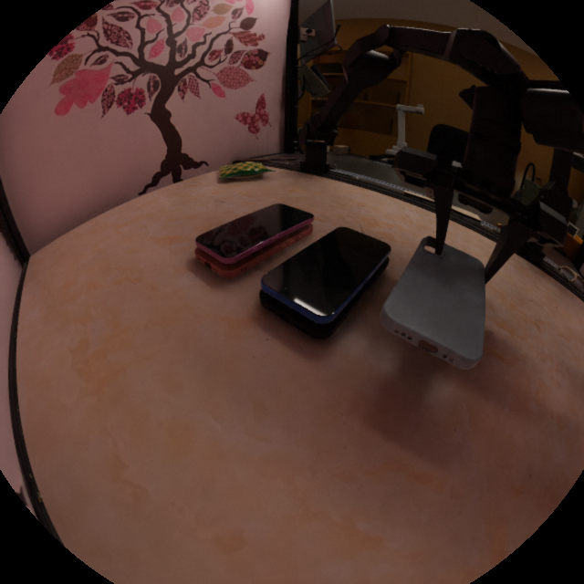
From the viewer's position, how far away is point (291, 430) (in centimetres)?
12.8

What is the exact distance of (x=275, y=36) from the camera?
19.80 inches

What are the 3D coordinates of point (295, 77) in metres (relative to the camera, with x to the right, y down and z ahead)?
(0.013, -0.852, 0.658)

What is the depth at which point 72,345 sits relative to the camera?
0.155m

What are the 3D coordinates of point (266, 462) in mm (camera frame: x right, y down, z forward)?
(-15, 99, 111)

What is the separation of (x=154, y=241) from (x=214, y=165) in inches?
21.10

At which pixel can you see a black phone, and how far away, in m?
(302, 282), 0.194 m

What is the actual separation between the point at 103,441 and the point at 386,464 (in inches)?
7.38

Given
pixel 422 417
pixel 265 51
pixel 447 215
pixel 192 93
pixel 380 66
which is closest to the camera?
pixel 422 417

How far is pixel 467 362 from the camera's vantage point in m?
0.105

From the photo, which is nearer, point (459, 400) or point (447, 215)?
point (459, 400)

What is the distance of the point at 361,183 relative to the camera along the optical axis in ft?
1.763

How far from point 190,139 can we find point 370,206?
57.3cm

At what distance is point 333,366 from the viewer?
0.536 ft

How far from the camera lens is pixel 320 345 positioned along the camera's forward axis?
0.178 m

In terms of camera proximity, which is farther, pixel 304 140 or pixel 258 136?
pixel 258 136

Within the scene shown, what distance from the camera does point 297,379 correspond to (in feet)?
0.510

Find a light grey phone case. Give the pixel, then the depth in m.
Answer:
(455, 320), 0.128 m

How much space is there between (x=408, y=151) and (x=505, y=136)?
10.1 cm
